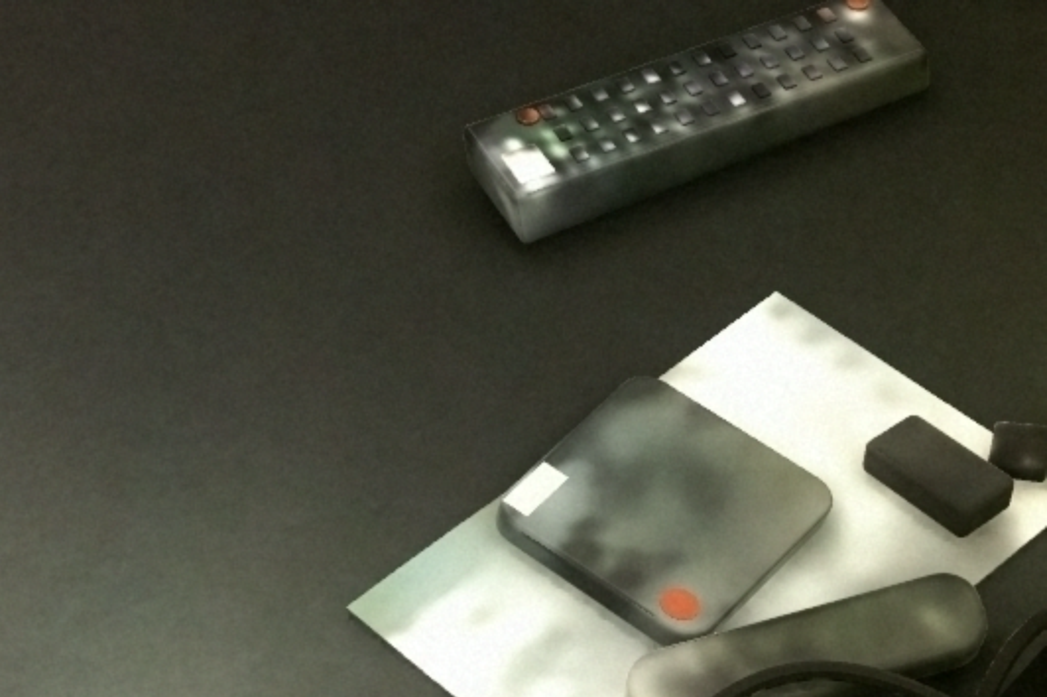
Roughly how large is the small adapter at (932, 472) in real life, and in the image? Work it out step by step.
Actual span ≈ 4.6 cm
Endpoints: (876, 435), (997, 515)
Apparent span = √((997 - 876)² + (515 - 435)²) = 145 px
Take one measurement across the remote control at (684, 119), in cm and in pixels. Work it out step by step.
Actual span ≈ 16.7 cm
Endpoints: (484, 189), (914, 39)
Apparent span = √((914 - 484)² + (189 - 39)²) = 455 px
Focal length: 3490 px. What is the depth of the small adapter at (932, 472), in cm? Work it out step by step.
Distance from the camera = focal length · actual span / apparent span = 3490 · 4.6 / 145 = 110.7 cm
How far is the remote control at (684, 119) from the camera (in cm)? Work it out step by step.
Distance from the camera = focal length · actual span / apparent span = 3490 · 16.7 / 455 = 128.1 cm
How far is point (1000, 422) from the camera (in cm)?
112.5
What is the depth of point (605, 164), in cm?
119.1
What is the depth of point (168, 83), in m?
1.264
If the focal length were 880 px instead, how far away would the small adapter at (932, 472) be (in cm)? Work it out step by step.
Distance from the camera = focal length · actual span / apparent span = 880 · 4.6 / 145 = 27.9 cm
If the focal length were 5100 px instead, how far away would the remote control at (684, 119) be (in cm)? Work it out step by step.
Distance from the camera = focal length · actual span / apparent span = 5100 · 16.7 / 455 = 187.2 cm
